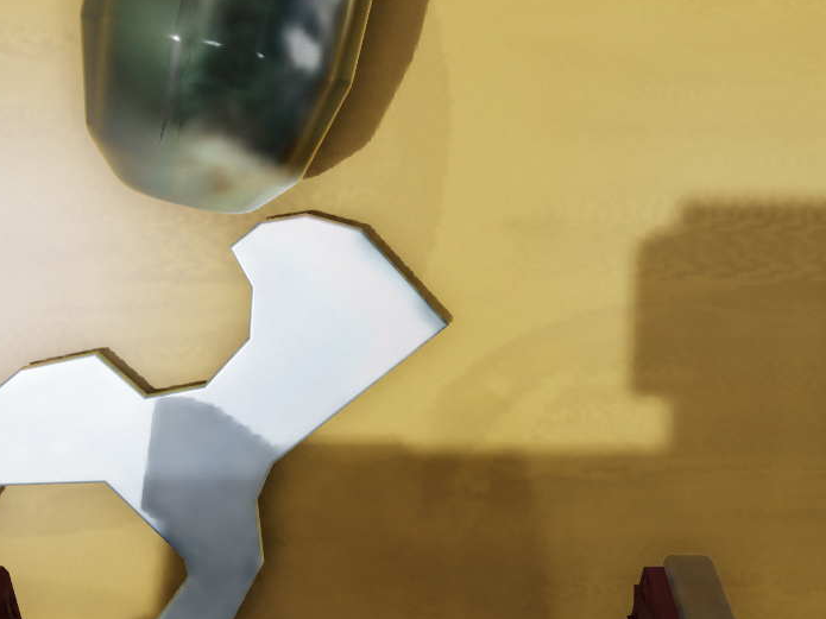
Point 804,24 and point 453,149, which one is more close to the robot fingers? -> point 453,149
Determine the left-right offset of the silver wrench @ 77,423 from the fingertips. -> left: 37 mm
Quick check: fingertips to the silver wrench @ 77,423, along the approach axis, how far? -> 36 mm
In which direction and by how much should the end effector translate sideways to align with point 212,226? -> left: 17 mm
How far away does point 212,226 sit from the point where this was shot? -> 145 mm
